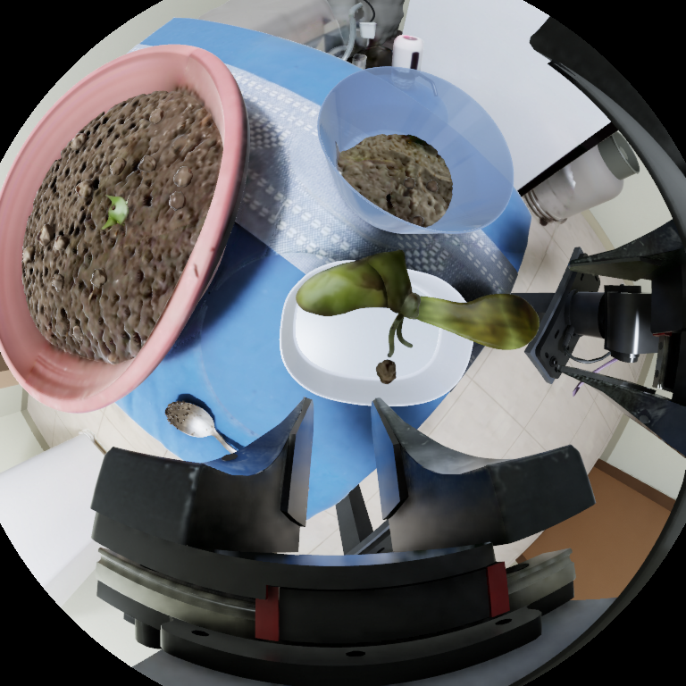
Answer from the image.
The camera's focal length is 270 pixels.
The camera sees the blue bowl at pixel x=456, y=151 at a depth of 215 millimeters.
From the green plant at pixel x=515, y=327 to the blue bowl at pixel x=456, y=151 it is 194 millimeters.
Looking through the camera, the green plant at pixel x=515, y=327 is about 185 millimeters away.
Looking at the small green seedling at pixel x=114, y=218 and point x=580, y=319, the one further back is point x=580, y=319.
